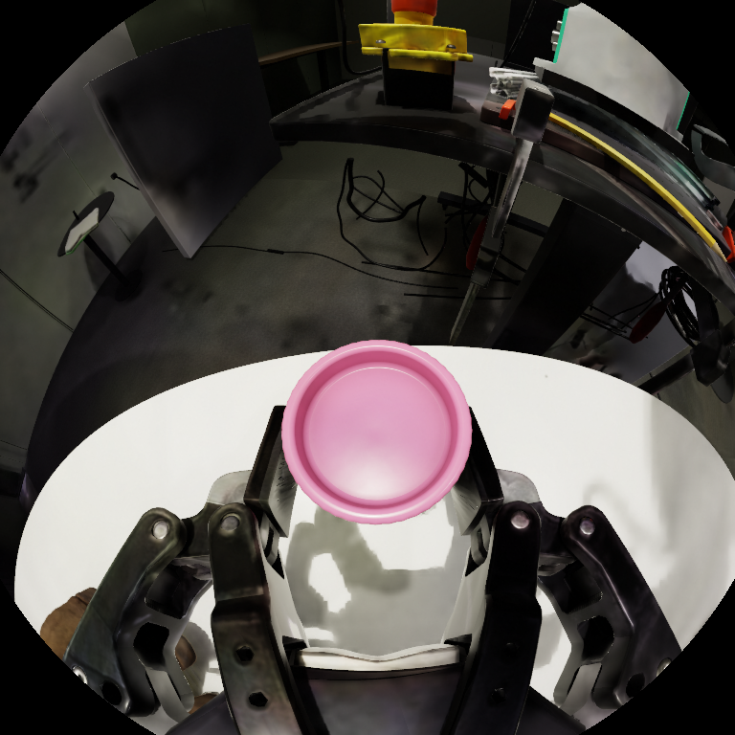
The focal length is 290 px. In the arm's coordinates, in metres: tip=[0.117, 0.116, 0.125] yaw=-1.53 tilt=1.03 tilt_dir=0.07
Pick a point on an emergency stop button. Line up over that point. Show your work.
Emergency stop button: pixel (410, 60)
Where the gripper would land: (373, 434)
Gap right in the image ~ 0.030 m
Gap up in the image ~ 0.212 m
Image right, in the arm's axes = (cos(yaw), sin(yaw)) = (cos(-1.53), sin(-1.53)) = (0.041, -0.999)
Image up, in the arm's axes = (-sin(yaw), cos(yaw)) = (0.999, 0.041)
Move = gap right * image right + gap up * image up = 0.030 * (0.041, -0.999) + 0.212 * (0.999, 0.041) = (0.213, -0.021) m
Goal = tip + move = (0.117, 0.116) + (0.213, -0.021) = (0.330, 0.095) m
Distance to move = sqrt(0.213**2 + (-0.021)**2) = 0.214 m
Lined up to begin with (within 0.02 m)? 0.214 >= 0.02, so no
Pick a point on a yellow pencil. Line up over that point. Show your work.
Yellow pencil: pixel (614, 153)
Where the gripper would land: (373, 434)
Gap right in the image ~ 0.167 m
Gap up in the image ~ 0.151 m
Image right, in the arm's axes = (cos(yaw), sin(yaw)) = (cos(-1.53), sin(-1.53)) = (0.041, -0.999)
Image up, in the arm's axes = (-sin(yaw), cos(yaw)) = (0.999, 0.041)
Move = gap right * image right + gap up * image up = 0.167 * (0.041, -0.999) + 0.151 * (0.999, 0.041) = (0.158, -0.161) m
Goal = tip + move = (0.117, 0.116) + (0.158, -0.161) = (0.275, -0.045) m
Distance to move = sqrt(0.158**2 + (-0.161)**2) = 0.226 m
Lined up to begin with (within 0.02 m)? 0.226 >= 0.02, so no
